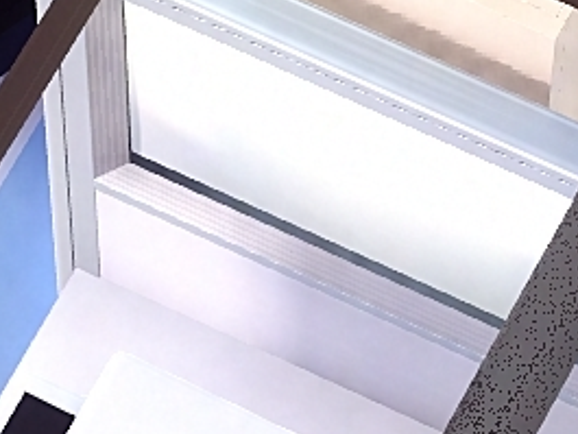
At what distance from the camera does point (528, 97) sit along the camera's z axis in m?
3.870

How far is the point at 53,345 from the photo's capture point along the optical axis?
13.986 ft

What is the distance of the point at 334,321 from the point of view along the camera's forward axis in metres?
4.166

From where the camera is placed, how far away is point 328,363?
422.9cm

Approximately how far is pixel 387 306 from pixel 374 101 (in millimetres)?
282

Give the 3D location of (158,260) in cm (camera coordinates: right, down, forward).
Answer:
(-8.3, 2.8, 421.6)

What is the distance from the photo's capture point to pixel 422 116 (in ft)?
12.612

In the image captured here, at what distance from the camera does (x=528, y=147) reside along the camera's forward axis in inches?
150.59

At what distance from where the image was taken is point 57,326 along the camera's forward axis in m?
4.269

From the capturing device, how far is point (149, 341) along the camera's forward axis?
167.89 inches

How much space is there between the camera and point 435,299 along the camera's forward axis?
4.116m

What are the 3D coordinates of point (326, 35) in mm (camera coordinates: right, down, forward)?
(21, -105, 3855)

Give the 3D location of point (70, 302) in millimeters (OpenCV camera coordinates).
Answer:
(-140, 55, 4276)

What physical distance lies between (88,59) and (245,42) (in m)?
0.160
